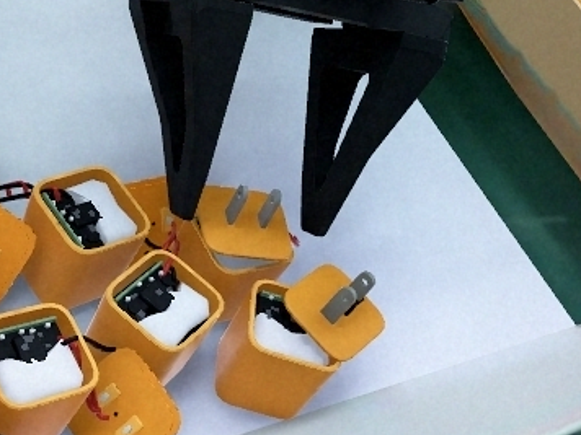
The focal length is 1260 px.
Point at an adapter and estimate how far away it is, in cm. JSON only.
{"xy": [253, 375], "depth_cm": 41.4}
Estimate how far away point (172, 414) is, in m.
0.385
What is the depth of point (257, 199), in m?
0.443
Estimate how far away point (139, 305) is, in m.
0.400
